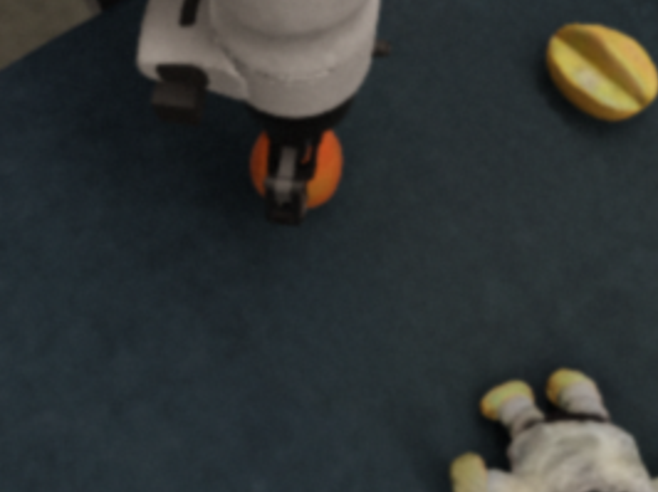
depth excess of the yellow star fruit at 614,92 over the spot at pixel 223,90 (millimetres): 205
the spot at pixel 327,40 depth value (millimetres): 328
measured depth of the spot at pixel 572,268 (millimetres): 603
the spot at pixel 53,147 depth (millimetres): 619
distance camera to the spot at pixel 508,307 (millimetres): 593
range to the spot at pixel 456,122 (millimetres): 635
